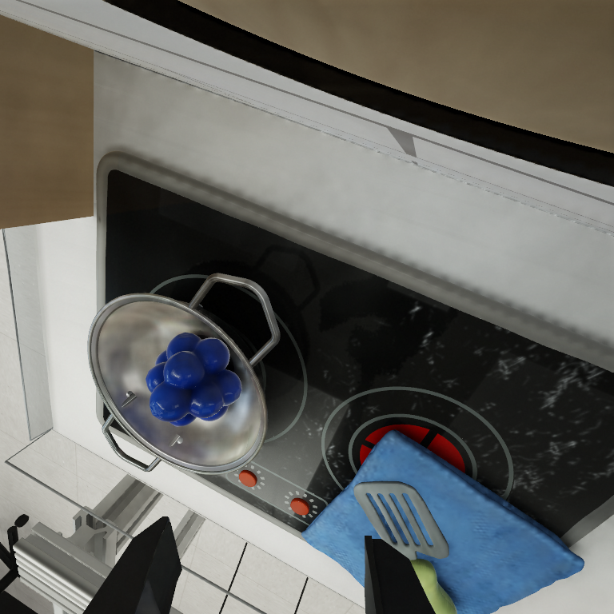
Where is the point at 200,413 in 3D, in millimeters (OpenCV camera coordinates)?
(-49, 49, 149)

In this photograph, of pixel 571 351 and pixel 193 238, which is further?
pixel 193 238

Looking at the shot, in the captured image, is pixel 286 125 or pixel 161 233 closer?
pixel 286 125

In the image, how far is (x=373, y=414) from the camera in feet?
0.52

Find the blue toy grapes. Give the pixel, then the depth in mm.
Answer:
[199,385], 152 mm

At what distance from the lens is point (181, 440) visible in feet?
0.59

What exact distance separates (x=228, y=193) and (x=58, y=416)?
0.24 meters

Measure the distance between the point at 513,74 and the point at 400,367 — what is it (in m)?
0.13

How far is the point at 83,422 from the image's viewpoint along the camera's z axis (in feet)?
0.82

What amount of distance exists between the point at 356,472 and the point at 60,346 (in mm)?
212

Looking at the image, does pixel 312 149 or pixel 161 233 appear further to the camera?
pixel 161 233

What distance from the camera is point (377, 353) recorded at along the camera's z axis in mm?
145

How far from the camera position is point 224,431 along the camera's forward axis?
178mm

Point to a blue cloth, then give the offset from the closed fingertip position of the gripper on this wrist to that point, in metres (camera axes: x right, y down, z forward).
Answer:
[508, 554], offset (0.107, 0.049, 0.060)

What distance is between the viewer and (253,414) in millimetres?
166

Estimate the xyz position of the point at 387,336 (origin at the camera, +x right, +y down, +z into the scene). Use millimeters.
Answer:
(35, 13, 141)

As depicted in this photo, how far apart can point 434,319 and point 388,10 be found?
0.12 metres

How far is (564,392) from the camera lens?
127mm

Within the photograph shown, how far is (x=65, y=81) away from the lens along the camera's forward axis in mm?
133
